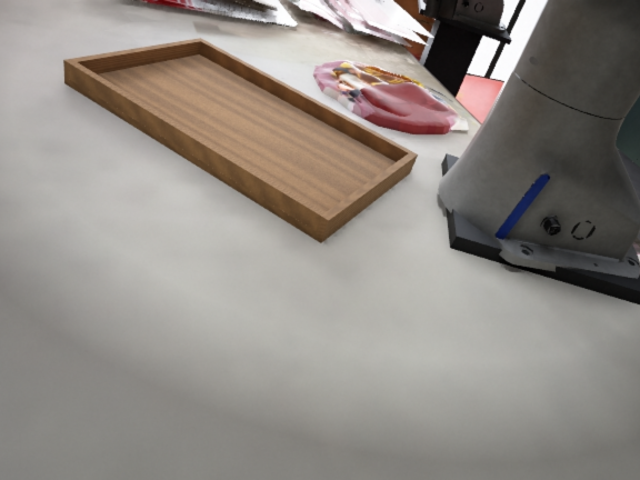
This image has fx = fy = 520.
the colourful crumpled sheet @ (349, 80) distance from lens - 28 inches
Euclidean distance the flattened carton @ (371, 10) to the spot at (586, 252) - 27 inches
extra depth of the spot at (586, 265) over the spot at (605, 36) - 4 inches
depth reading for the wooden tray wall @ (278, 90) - 25 inches
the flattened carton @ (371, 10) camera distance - 39 inches
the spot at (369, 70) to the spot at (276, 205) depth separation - 13 inches
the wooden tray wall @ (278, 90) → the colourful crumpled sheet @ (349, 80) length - 5 inches
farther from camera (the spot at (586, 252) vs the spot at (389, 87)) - the spot at (389, 87)
